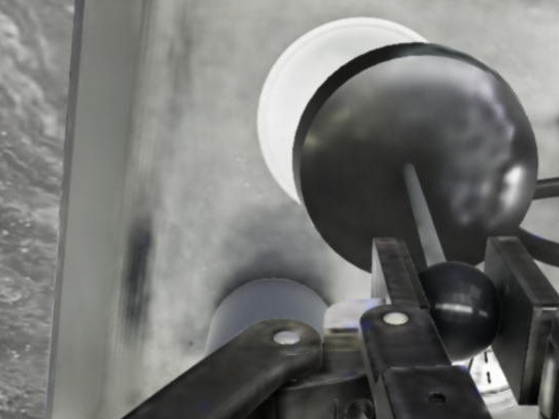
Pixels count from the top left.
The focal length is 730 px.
what's the real distance point column 30, row 121 to point column 62, row 397
[cm] Digits only. 16.4
what's the real distance point column 375, row 98 to point column 169, row 395
[cm] Digits only. 18.8
what's the real distance point column 231, row 312 to point column 209, row 20
[cm] Digits only. 17.9
closer to camera: point column 169, row 395 or point column 375, row 98? point column 169, row 395
